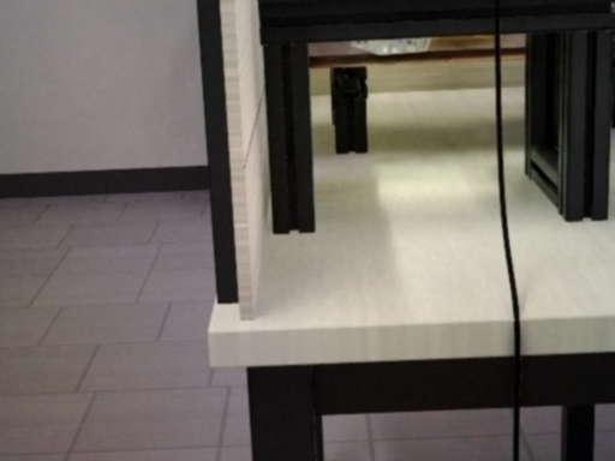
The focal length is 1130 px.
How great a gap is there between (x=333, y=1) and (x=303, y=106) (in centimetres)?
9.7

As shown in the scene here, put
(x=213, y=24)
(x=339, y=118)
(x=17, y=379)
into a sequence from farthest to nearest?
(x=17, y=379), (x=339, y=118), (x=213, y=24)

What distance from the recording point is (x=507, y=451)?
2.204 meters

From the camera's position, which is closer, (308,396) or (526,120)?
(308,396)

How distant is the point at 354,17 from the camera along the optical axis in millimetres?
1015

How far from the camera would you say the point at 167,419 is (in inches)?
95.16

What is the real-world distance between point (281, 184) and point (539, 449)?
1.344 meters

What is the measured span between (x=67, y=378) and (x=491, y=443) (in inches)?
40.27

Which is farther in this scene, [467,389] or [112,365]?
[112,365]

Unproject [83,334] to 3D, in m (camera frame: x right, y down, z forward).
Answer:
(-0.584, 0.271, 2.947)

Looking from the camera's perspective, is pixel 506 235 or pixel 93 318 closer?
pixel 506 235

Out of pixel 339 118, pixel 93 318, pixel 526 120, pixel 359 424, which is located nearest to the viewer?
pixel 526 120

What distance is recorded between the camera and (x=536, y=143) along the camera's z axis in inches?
47.69

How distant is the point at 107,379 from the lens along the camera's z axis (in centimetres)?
264.3

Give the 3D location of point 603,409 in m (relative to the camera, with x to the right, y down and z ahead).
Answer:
(0.621, 0.377, 2.369)

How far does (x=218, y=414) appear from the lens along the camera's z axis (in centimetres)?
242.9

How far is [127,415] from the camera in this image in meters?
2.444

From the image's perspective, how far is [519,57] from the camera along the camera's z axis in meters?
1.299

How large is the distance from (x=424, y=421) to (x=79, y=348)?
0.962 m

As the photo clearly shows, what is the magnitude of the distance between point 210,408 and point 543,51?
147.4cm

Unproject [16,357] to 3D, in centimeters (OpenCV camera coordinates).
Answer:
(-72.5, 31.5, 281.0)

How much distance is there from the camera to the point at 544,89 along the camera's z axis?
119.6 centimetres

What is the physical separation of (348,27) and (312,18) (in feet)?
0.114
